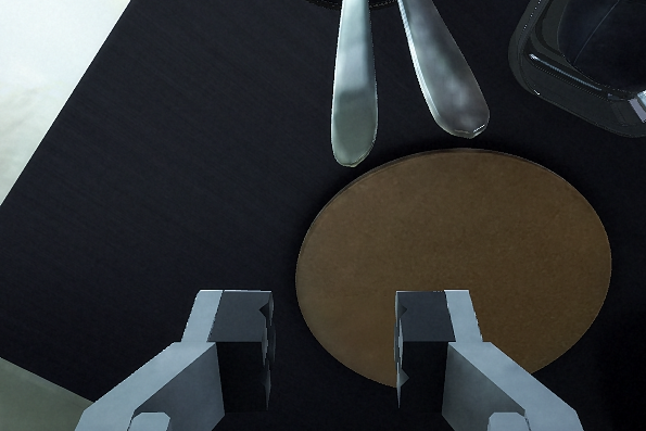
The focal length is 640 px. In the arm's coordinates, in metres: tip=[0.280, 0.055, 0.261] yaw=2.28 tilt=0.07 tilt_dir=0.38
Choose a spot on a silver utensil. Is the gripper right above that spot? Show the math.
Silver utensil: pixel (442, 53)
Going straight down, the gripper lands at: (351, 19)
Offset right in the image ≈ 0.026 m
Offset up in the image ≈ 0.036 m (measured in the arm's xy plane; from this camera angle, the point appears below the landing spot)
Image right, in the arm's axes = (cos(yaw), sin(yaw)) = (cos(2.28), sin(2.28)) = (-0.651, 0.759)
Image up, in the arm's axes = (-sin(yaw), cos(yaw)) = (-0.759, -0.651)
Move = offset right · image right + offset up · image up = 0.026 · (-0.651, 0.759) + 0.036 · (-0.759, -0.651) = (-0.044, -0.004) m
Goal = tip + move = (0.280, 0.055) + (-0.044, -0.004) = (0.236, 0.051) m
Length of the move = √((-0.044)² + (-0.004)²) = 0.044 m
Lined up (within 0.02 m)? 0.044 ≥ 0.02, so no
